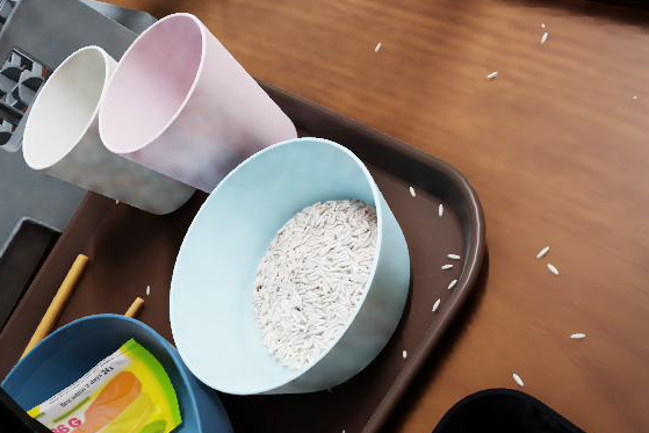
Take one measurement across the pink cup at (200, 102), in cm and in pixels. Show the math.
Actual size ~ 7.0 cm
Opposite edges: (135, 162), (241, 66)
Size in pixels = sqrt((241 - 135)**2 + (162 - 66)**2) = 143 px
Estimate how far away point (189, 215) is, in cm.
41.9
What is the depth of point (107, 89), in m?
0.351
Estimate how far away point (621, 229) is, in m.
0.263
